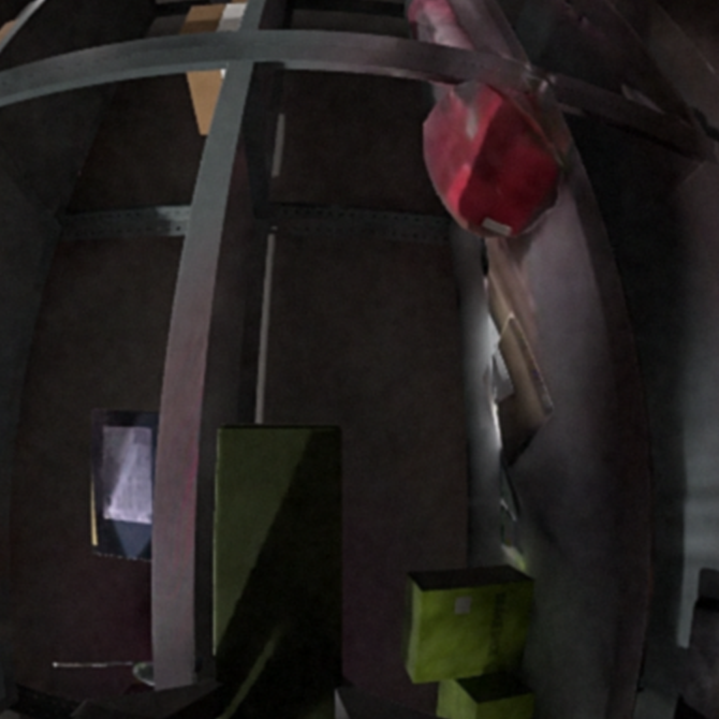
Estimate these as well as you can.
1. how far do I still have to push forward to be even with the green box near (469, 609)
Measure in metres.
about 0.312 m
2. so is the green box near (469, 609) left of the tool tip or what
nope
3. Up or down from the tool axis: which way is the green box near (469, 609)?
down
